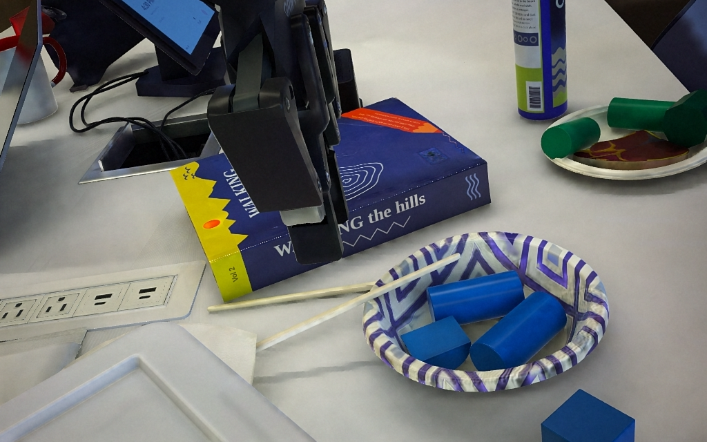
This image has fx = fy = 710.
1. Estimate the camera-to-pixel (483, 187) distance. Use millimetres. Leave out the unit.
604
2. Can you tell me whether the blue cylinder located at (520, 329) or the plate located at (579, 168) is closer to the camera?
blue cylinder
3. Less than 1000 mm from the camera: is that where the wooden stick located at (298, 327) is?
yes
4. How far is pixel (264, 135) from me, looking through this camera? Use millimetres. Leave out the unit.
244
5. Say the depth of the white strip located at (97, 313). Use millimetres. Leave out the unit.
571
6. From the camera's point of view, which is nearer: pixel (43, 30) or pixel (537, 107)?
pixel (537, 107)
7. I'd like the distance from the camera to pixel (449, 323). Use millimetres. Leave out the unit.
456
